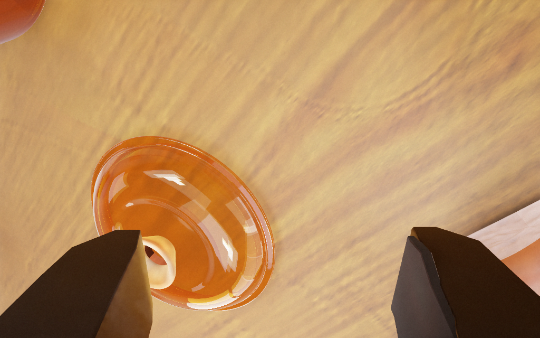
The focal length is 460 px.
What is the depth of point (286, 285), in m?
0.192
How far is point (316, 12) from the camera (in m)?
0.134
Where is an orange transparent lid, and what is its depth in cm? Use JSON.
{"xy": [136, 187], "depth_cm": 17.3}
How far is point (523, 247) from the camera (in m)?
0.121
